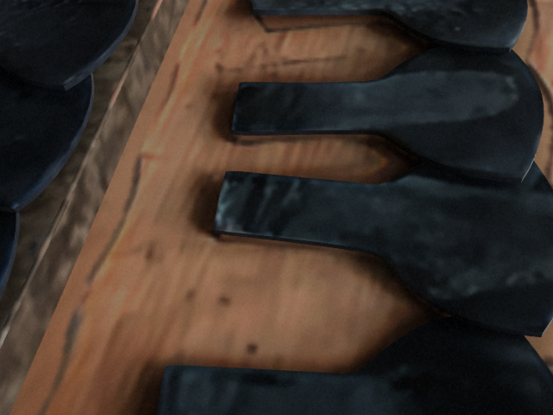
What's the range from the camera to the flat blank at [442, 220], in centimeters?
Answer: 14.9 cm from the camera.
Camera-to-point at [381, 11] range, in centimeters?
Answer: Roughly 19.0 cm from the viewpoint.
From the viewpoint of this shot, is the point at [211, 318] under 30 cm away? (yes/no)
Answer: Yes
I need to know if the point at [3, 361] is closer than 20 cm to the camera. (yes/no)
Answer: Yes
